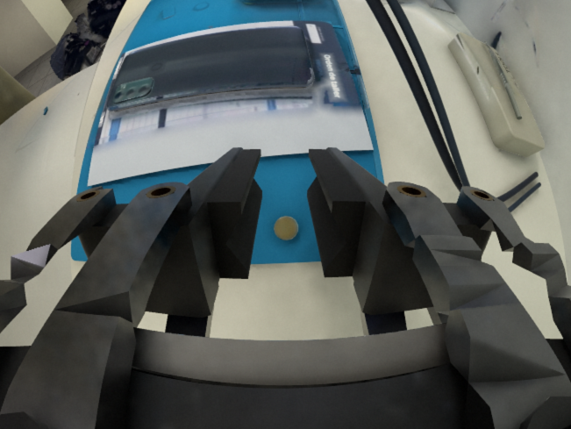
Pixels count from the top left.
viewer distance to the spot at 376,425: 1.3 cm
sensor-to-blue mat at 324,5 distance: 20.1 cm
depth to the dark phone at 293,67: 16.4 cm
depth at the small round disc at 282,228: 14.6 cm
